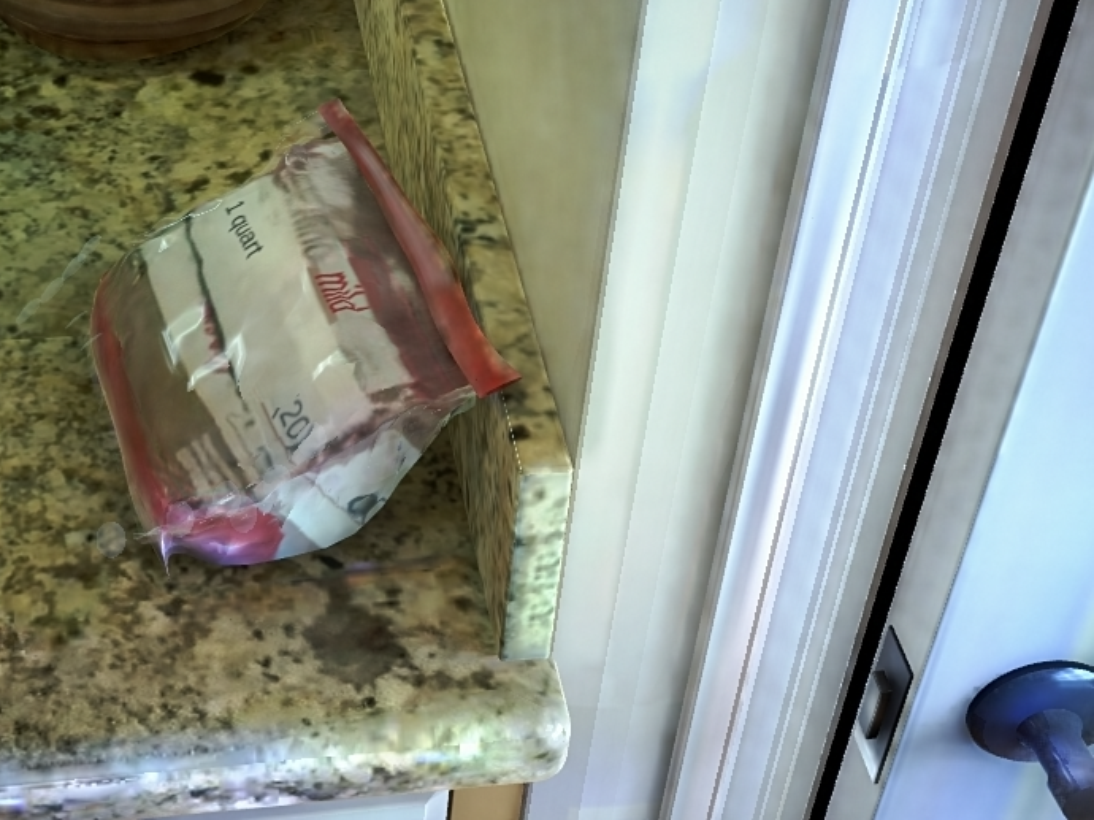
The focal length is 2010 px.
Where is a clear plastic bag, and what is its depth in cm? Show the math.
Location: (279, 386)
Opposite edges: (119, 472), (442, 241)
Size in the image = √((442 - 119)² + (472 - 241)²) = 397 px
Physical size ≈ 15.4 cm
Distance = focal length · physical size / size in the image = 2010 · 15.4 / 397 = 78.0 cm
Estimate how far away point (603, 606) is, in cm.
74.4
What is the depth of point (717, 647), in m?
0.754
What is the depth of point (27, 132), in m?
0.983
